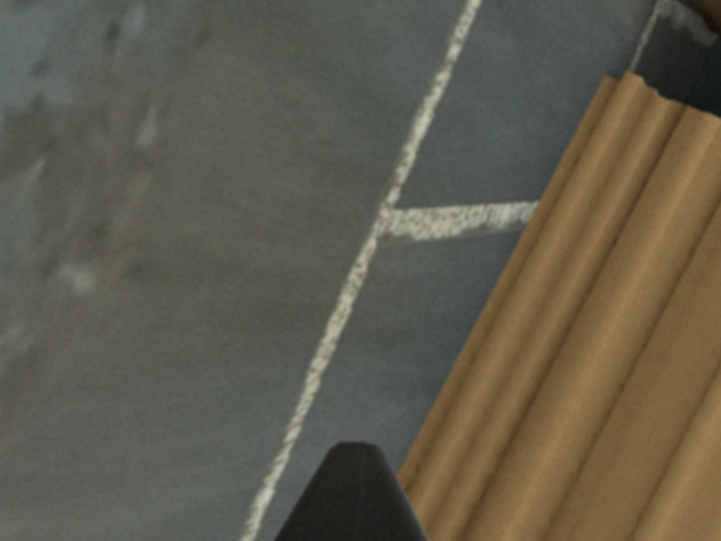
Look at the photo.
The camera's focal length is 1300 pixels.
Q1. what is distance of the surface at column 649, row 7 to the camera
A1. 1669 mm.

Q2. How far does the surface at column 694, row 285 sit from the surface at column 149, row 258?
A2. 876 mm.

Q3. Depth to the surface at column 149, row 258, please.
A3. 884 mm.

Q4. Say whether the surface at column 694, row 285 sits closer to the lens than the surface at column 135, row 413 does. (Y/N)
A4. N.

Q5. Is the surface at column 391, row 150 less than 660 mm from the camera? (Y/N)
A5. N.

Q6. Work out how far the surface at column 391, row 150 is from the surface at column 202, row 509.
A6. 362 mm.

Q7. The surface at column 202, row 509: less than 2000 mm from camera? (Y/N)
A7. Y.

